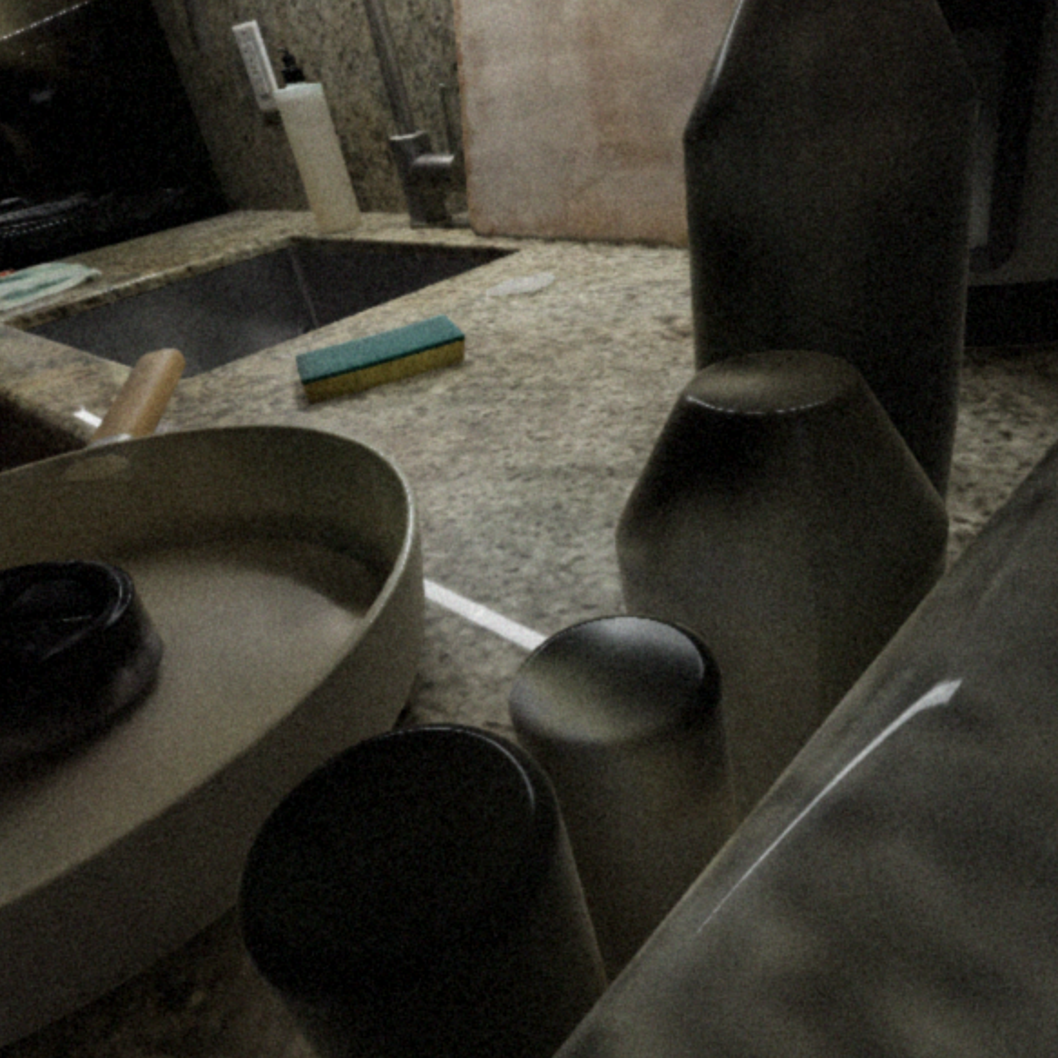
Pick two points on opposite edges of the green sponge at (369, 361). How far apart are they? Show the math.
True size ≈ 11.5 cm
Edge pixels: (301, 380), (464, 335)
Size in the image = √((464 - 301)² + (380 - 335)²) = 169 px
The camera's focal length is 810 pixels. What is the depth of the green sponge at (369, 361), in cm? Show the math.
Depth = focal length · true size / size in the image = 810 · 11.5 / 169 = 55.1 cm
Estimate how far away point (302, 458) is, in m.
0.372
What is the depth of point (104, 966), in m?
0.192
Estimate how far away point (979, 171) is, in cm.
41.3
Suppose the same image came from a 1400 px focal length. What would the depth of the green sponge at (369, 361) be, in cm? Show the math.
Depth = focal length · true size / size in the image = 1400 · 11.5 / 169 = 95.3 cm
